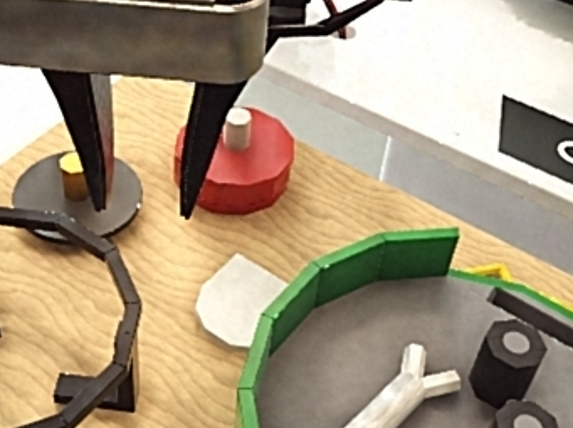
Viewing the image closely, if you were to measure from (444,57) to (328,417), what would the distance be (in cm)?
41.4

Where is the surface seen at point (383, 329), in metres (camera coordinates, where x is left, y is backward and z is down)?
(-0.037, -0.354, 0.044)

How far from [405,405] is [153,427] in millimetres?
106

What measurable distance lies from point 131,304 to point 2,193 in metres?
0.13

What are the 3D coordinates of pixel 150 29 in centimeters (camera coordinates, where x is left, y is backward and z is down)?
(3.1, -20.9, -4.3)

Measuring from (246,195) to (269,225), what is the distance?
0.065ft

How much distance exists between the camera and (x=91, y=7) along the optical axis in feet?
0.67

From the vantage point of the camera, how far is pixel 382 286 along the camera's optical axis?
14.55 inches

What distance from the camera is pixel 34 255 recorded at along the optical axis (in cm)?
42.3

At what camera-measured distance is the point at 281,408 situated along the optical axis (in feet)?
1.07

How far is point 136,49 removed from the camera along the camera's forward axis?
214 mm

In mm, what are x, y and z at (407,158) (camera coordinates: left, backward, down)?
(-109, -833, -50)

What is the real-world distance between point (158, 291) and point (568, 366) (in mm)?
177

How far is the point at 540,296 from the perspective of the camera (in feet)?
1.23

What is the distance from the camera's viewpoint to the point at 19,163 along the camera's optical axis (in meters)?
0.46

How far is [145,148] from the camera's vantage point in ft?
1.57

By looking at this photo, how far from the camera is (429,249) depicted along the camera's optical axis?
36.2 cm

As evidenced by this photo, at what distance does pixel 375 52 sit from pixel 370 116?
0.223 ft
